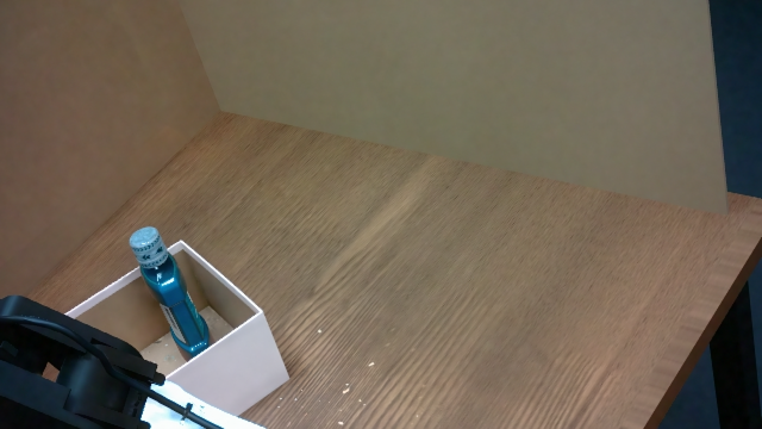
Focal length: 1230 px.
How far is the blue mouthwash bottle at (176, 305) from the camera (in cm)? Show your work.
True size: about 3.2 cm
Endpoints: (164, 312), (191, 299)
Apparent size = sqrt((191 - 164)^2 + (312 - 299)^2) = 30 px
Distance from the camera = focal length * true size / apparent size = 1230 * 3.2 / 30 = 131.2 cm
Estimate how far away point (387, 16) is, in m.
1.462
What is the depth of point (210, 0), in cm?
164.3
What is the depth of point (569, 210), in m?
1.423
